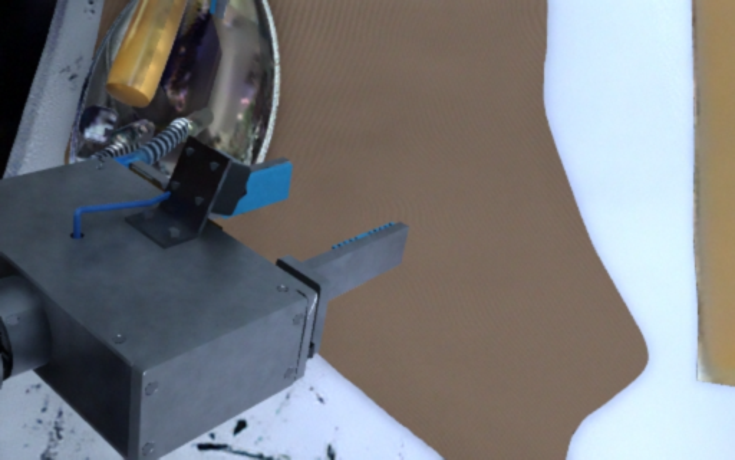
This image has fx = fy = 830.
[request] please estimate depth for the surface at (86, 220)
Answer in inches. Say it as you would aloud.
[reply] Fourteen inches.
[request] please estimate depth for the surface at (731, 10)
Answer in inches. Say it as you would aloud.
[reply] Twenty-seven inches.
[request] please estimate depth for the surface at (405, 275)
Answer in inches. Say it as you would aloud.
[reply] Twenty-four inches.
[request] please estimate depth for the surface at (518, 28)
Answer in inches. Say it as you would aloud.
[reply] Twenty-six inches.
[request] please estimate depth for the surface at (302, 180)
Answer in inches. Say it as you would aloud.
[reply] Twenty-four inches.
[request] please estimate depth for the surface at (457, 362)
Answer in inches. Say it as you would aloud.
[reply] Twenty-three inches.
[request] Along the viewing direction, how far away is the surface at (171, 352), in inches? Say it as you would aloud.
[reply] Eleven inches.
